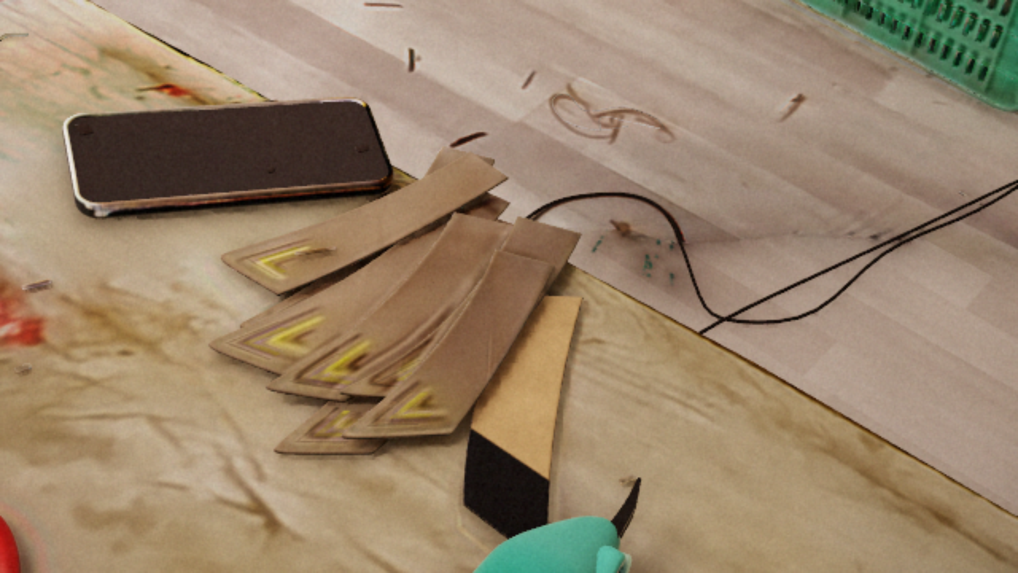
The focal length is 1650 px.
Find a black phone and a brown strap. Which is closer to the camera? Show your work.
Black phone: at (339, 145), depth ≈ 87.2 cm
Brown strap: at (333, 366), depth ≈ 75.8 cm
Compare the depths: 75.8 < 87.2
Closer: brown strap
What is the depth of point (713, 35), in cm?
194.0
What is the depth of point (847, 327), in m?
1.600
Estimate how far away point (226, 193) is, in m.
0.833
